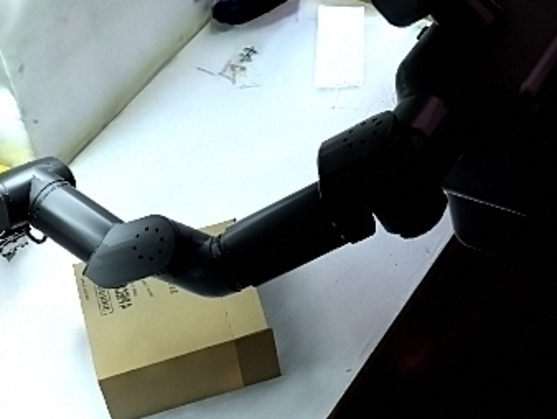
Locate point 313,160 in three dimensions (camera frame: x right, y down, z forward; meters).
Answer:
(0.058, -0.079, 2.237)

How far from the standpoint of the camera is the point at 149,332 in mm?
1898

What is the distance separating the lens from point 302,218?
1.648 m

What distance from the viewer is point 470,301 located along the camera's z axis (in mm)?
3004

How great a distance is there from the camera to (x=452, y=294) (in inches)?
119.03

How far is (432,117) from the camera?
1.647 metres

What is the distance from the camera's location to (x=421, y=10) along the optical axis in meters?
1.672

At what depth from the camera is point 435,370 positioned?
289.2cm

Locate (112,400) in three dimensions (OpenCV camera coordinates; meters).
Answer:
(-0.225, 0.258, 1.891)

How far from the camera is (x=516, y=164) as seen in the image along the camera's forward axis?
1.669 metres

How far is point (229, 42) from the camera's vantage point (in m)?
2.474

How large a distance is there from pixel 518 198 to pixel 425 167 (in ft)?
0.515

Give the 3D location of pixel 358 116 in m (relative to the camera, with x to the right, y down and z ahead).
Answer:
(0.134, -0.156, 2.295)
